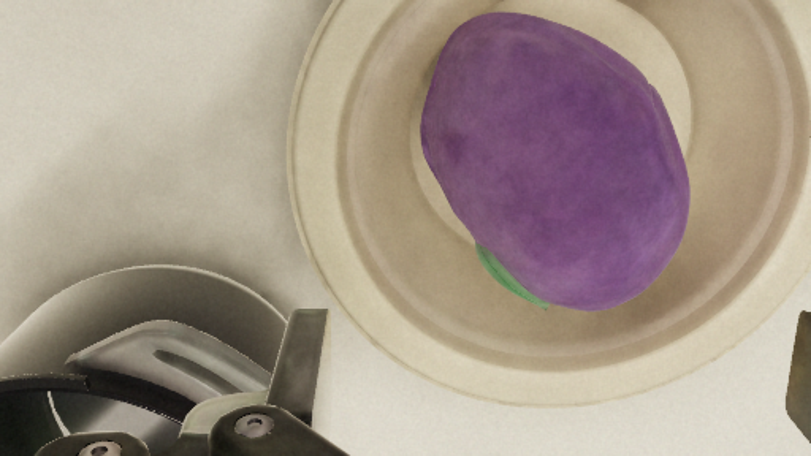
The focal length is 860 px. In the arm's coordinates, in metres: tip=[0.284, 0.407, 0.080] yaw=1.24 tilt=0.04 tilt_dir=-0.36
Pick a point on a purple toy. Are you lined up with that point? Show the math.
Purple toy: at (520, 135)
Spot straight below the gripper: (512, 225)
Gap right in the picture ≈ 0.001 m
Gap up in the picture ≈ 0.025 m
Picture right, in the arm's axes = (cos(yaw), sin(yaw)) = (cos(1.24), sin(1.24)) = (0.325, 0.946)
Picture up, in the arm's axes = (-sin(yaw), cos(yaw)) = (-0.946, 0.325)
Move = gap right × picture right + gap up × picture up = 0.001 × (0.325, 0.946) + 0.025 × (-0.946, 0.325) = (-0.023, 0.009) m
Goal = tip + move = (0.284, 0.407) + (-0.023, 0.009) = (0.261, 0.416) m
Distance to move = √((-0.023)² + 0.009²) = 0.025 m
Lined up (within 0.02 m)? 0.025 ≥ 0.02, so no
